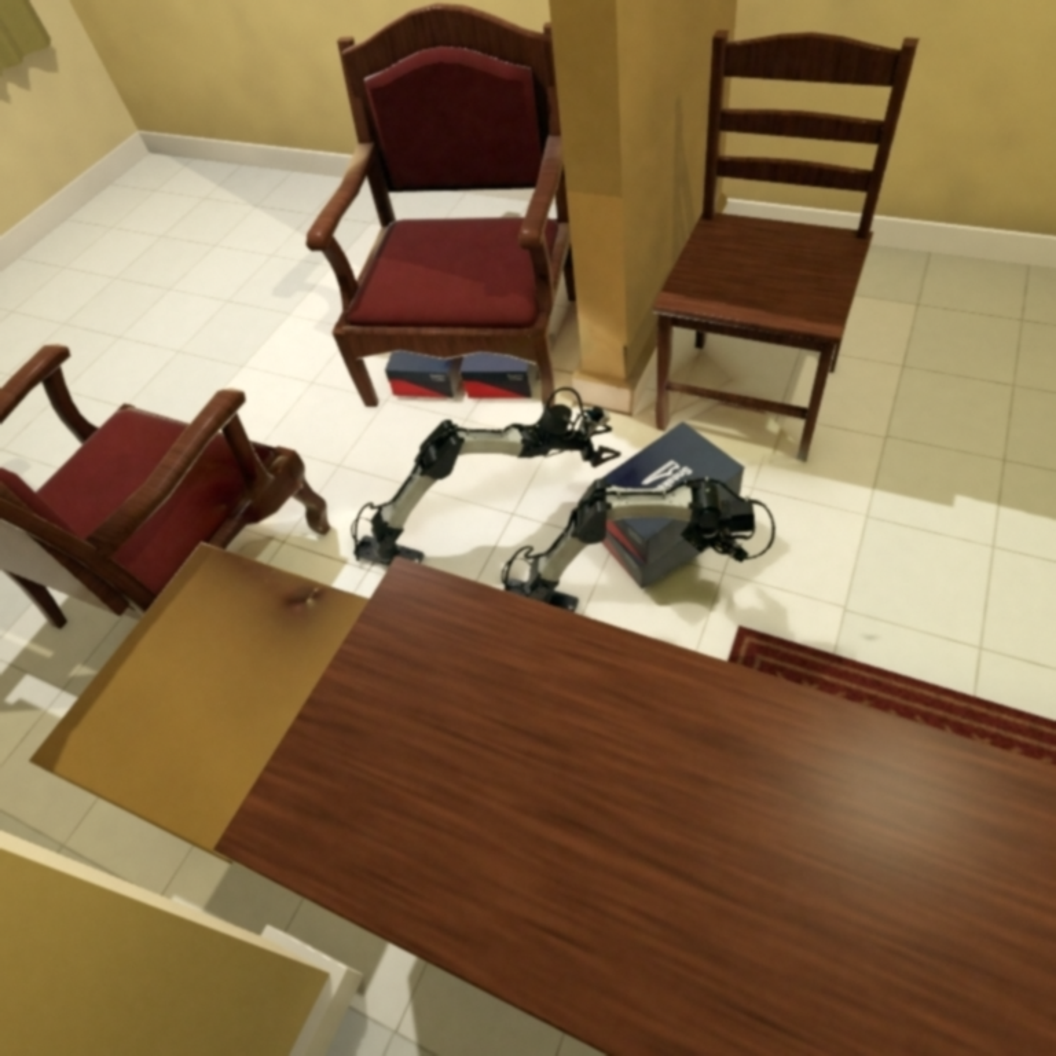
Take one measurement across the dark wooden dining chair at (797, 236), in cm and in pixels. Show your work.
Physical size: about 45.4 cm
Endpoints: (700, 214), (867, 252)
Apparent size = sqrt((867 - 700)^2 + (252 - 214)^2) = 171 px
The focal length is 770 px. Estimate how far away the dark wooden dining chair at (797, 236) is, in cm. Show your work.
Depth = focal length * physical size / apparent size = 770 * 45.4 / 171 = 204.4 cm
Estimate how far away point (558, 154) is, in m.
2.19
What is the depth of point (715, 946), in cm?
78.9
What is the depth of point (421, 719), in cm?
97.9
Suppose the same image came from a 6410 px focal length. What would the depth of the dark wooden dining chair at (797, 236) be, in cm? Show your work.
Depth = focal length * physical size / apparent size = 6410 * 45.4 / 171 = 1701.8 cm
